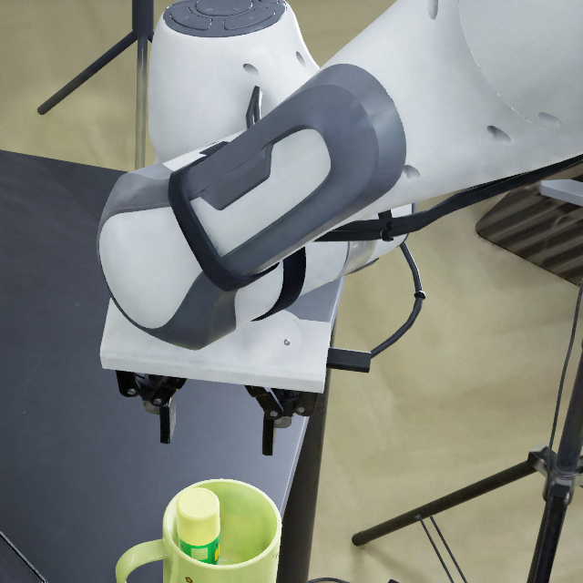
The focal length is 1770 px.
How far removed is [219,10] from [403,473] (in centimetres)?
154.8

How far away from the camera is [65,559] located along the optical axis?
4.510 feet

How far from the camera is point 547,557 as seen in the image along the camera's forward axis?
1928 millimetres

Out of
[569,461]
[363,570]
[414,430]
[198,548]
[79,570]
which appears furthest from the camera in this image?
[414,430]

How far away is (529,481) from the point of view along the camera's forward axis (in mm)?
2460

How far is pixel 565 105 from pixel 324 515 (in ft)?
5.645

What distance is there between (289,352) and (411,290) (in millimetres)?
1722

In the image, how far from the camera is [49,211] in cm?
168.3

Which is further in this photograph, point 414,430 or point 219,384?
point 414,430

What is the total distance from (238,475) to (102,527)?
123 mm

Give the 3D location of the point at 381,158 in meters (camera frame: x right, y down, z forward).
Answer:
(0.039, -0.058, 0.765)

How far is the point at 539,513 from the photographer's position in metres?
2.418

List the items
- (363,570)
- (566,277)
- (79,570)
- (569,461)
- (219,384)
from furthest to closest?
1. (566,277)
2. (363,570)
3. (569,461)
4. (219,384)
5. (79,570)

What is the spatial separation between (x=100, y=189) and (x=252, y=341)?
71.2 centimetres

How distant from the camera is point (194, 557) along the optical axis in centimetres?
128.4

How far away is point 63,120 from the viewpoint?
3.002 m

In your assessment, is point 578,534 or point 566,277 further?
point 566,277

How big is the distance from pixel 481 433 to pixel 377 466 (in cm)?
16.8

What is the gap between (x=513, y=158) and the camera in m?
0.761

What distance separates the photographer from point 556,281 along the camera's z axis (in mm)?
2776

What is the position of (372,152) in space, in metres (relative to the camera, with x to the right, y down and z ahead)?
(0.035, -0.060, 0.766)

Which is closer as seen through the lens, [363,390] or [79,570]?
[79,570]

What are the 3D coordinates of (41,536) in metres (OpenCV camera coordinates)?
(-0.196, 0.192, 1.390)
